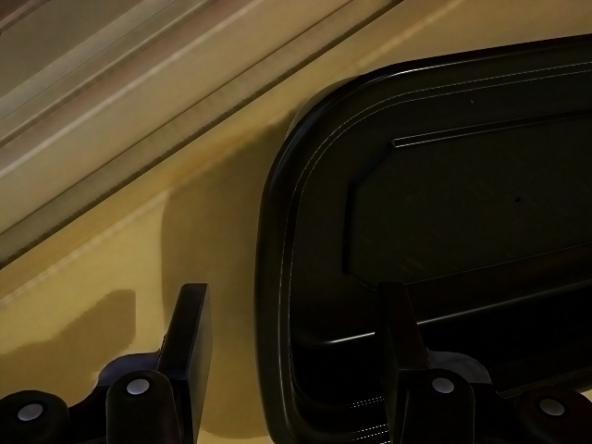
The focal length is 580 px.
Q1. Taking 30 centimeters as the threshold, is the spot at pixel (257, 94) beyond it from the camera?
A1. no

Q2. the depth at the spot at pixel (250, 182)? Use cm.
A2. 18 centimeters

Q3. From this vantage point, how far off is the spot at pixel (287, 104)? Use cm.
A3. 18 centimeters

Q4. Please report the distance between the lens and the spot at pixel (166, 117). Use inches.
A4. 8 inches

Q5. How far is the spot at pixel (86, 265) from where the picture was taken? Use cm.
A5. 18 centimeters

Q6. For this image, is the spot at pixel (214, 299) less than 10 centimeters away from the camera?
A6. no

